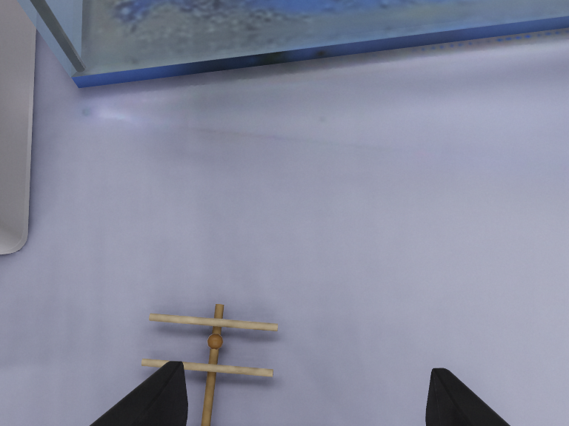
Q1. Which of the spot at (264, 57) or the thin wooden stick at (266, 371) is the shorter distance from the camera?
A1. Pretty sure it's the thin wooden stick at (266, 371).

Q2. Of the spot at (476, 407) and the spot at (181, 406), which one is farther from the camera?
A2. The spot at (181, 406) is further away.

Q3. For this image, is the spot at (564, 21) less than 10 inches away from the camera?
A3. yes

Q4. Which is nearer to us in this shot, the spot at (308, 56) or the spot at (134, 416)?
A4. Should be the spot at (134, 416).

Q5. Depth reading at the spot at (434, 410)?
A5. The depth is 4.2 inches.

